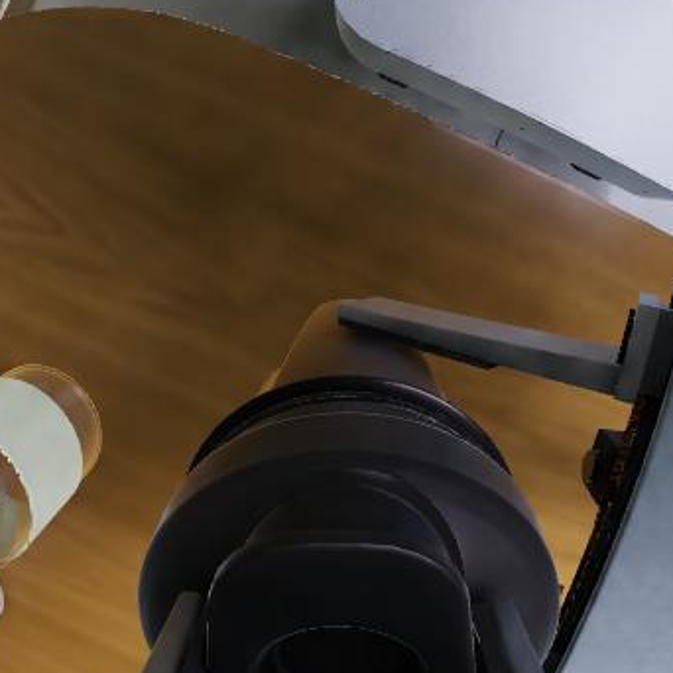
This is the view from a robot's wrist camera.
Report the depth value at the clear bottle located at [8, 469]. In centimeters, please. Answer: It's roughly 25.3 cm from the lens.
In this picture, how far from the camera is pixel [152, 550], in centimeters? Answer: Roughly 11.4 cm.
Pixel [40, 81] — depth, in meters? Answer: Pixel [40, 81] sits about 0.309 m away.
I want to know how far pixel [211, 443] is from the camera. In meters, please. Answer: I'd estimate 0.152 m.
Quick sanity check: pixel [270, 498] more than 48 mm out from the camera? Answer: Yes.
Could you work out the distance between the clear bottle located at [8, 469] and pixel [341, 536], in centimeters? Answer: The distance is about 23.5 cm.
